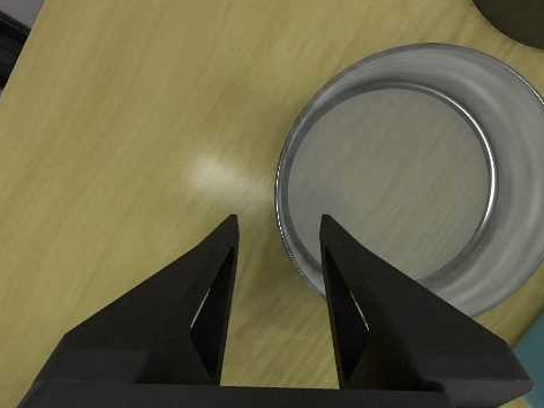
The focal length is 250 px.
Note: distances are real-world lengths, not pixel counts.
Pixel 499,261 and pixel 188,348 sit about 17.7 centimetres from each other.
In the real scene, pixel 145,331 and pixel 522,243 are separated by 18.9 centimetres, point to point.
Of pixel 356,252 and pixel 499,261, the one with the larger depth is pixel 499,261.
In this image, the depth of pixel 522,243 is roughly 14.0 centimetres.
